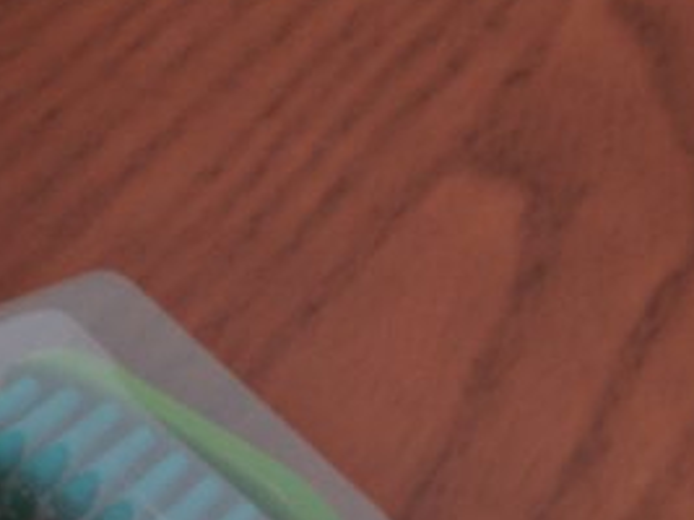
> Range to the surface at (471, 63)?
a. 21.9cm b. 39.8cm c. 72.2cm d. 131.2cm
a
> Say the depth of the surface at (570, 32).
a. 22.7cm b. 32.9cm
a
> From the viewpoint of this shot, is the surface at (456, 245) under 40cm away?
a. Yes b. No
a
> Of the two, the surface at (604, 170) and the surface at (310, 365), which one is farther back?
a. the surface at (604, 170) b. the surface at (310, 365)
a
> How far back from the lens is the surface at (508, 399)?
a. 10.4cm b. 18.7cm c. 3.2cm d. 5.8cm
b
> distance camera the surface at (375, 198)
a. 5.0cm b. 40.0cm c. 20.0cm d. 10.0cm
c
